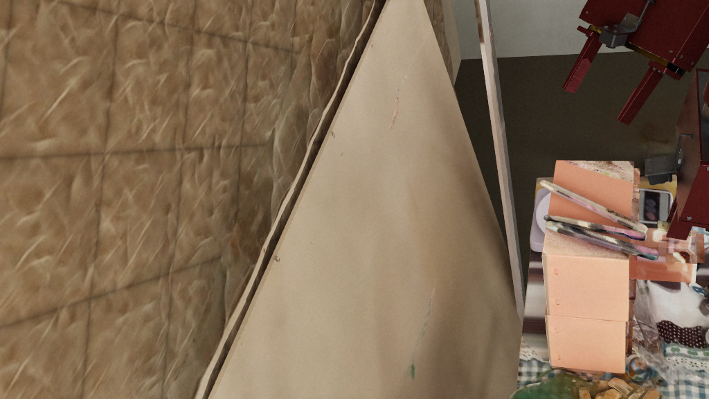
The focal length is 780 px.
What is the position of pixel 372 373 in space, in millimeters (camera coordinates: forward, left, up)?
(1147, -26, -255)

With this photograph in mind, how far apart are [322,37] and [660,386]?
66.5 cm

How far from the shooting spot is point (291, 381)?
942 mm

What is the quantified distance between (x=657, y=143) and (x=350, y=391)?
1.719m

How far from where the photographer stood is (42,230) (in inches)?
23.10

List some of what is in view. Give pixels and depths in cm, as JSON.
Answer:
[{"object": "clear bag", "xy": [644, 314], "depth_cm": 110.9}, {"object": "mottled pen", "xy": [651, 256], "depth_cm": 90.9}, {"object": "peach drawer organiser", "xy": [591, 341], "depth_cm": 105.1}]

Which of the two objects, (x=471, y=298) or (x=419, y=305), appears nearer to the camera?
(x=419, y=305)

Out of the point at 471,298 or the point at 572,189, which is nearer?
the point at 572,189

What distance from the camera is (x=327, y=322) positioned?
3.395ft

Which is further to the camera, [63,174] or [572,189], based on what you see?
[572,189]

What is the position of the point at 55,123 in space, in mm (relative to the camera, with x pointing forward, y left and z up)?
(599, 229, 58)

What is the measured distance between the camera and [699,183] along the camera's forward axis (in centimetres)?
76.2

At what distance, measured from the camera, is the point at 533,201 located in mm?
2384

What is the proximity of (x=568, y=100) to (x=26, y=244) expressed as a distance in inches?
93.27

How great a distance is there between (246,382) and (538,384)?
0.447 meters

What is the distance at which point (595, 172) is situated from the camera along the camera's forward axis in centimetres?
104.3

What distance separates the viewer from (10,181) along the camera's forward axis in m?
0.559

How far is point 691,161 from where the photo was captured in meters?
0.791
